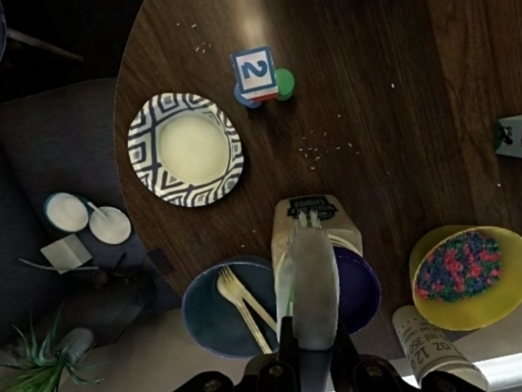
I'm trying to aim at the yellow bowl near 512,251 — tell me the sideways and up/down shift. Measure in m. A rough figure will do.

right: 0.32, up: 0.01

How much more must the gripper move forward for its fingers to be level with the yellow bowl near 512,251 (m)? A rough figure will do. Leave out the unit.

0.23

